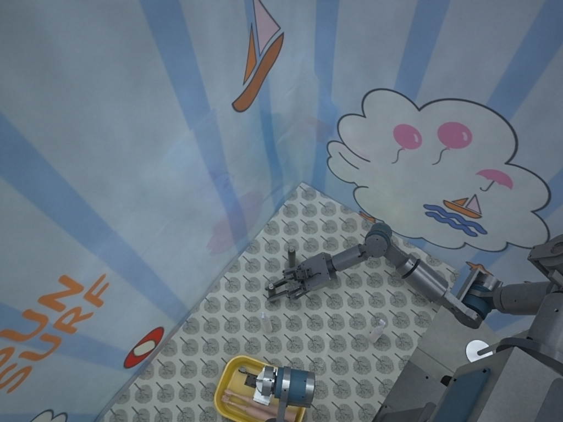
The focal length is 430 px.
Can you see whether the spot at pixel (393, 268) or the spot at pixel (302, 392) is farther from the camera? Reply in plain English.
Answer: The spot at pixel (393, 268), by depth.
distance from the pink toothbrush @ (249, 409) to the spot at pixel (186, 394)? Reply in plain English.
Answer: They're about 0.19 m apart.
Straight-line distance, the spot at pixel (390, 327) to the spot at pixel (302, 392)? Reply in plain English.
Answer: Roughly 0.53 m.
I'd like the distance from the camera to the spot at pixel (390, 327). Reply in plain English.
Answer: The depth is 1.28 m.
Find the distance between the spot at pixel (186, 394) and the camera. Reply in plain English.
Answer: That's 1.22 m.
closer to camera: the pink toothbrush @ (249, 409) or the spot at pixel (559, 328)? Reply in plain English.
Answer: The spot at pixel (559, 328) is the nearer one.
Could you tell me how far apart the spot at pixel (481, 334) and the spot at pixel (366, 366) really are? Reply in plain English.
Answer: It comes to 1.01 m.
